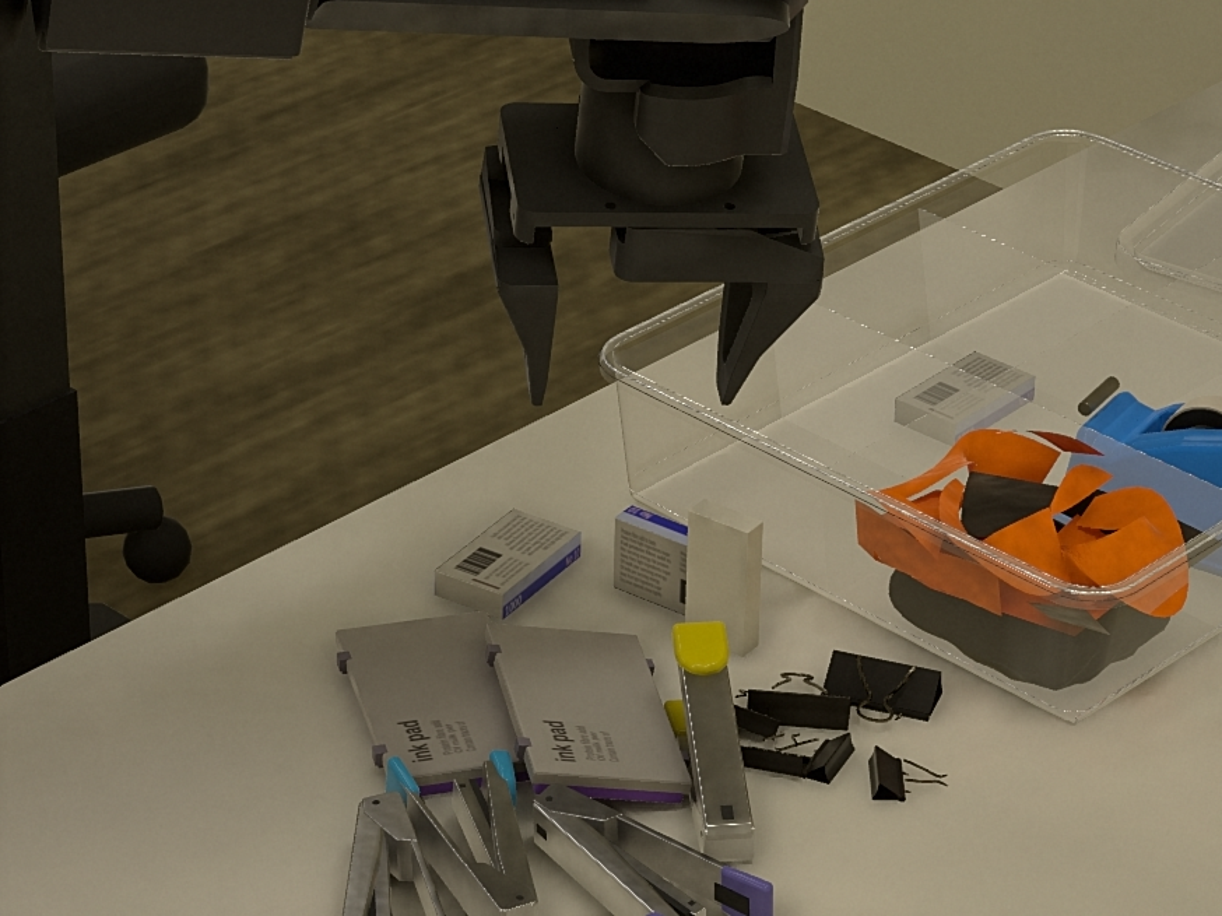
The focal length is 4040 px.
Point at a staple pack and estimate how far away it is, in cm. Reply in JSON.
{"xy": [516, 539], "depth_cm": 150.6}
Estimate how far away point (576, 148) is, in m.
1.35
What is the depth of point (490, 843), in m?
1.33
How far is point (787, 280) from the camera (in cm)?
136.0
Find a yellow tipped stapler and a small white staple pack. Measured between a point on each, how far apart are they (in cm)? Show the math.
Yellow tipped stapler: at (723, 767), depth ~ 136.2 cm
Small white staple pack: at (715, 526), depth ~ 144.2 cm
Offset across the image ~ 7.8 cm
Depth offset = 144.2 - 136.2 = 8.0 cm
Straight-line distance = sqrt(offset across the image**2 + depth offset**2) = sqrt(7.8**2 + 8.0**2) = 11.2 cm
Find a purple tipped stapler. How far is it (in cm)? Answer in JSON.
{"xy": [582, 832], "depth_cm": 133.2}
